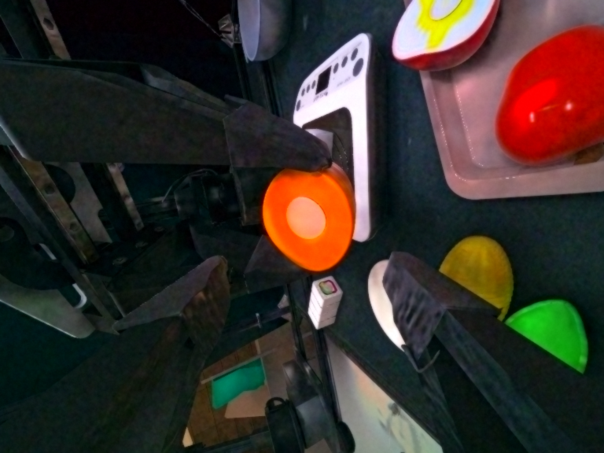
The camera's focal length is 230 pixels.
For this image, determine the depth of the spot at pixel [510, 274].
12.9 centimeters or so.
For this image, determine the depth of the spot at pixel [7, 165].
6.8 centimeters or so.
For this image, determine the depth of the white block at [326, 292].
35.4 centimeters or so.
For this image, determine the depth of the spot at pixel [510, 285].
13.0 centimeters or so.
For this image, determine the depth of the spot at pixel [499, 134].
11.4 centimeters or so.
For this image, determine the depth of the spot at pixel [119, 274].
8.7 centimeters or so.
